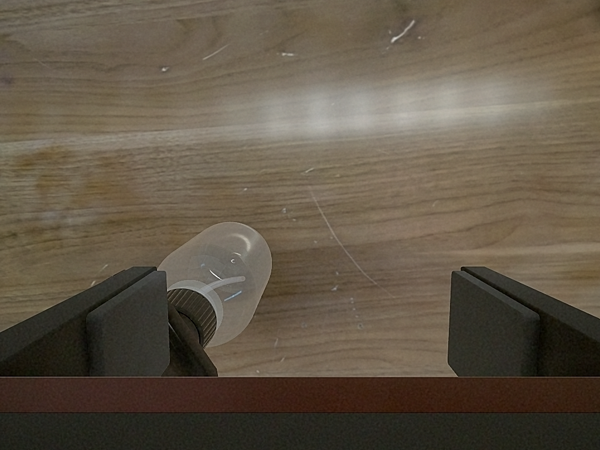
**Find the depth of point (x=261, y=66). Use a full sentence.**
Relative to the camera, point (x=261, y=66) sits at a depth of 295 mm.

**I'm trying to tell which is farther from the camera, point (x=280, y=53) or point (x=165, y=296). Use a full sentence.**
Out of point (x=280, y=53) and point (x=165, y=296), the one further from the camera is point (x=280, y=53).

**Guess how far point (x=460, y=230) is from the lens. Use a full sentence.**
The distance from the camera to point (x=460, y=230) comes out to 309 mm.

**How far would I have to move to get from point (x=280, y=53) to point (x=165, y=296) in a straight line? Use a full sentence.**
Going straight from point (x=280, y=53) to point (x=165, y=296) covers 235 mm.

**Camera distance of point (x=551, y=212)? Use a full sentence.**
Looking through the camera, point (x=551, y=212) is about 304 mm away.

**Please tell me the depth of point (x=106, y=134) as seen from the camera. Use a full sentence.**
In this image, the depth of point (x=106, y=134) is roughly 308 mm.

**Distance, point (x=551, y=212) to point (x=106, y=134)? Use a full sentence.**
Point (x=106, y=134) lies at a distance from point (x=551, y=212) of about 342 mm.

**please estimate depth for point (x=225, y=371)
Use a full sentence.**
Along the camera's viewing axis, point (x=225, y=371) is 337 mm out.

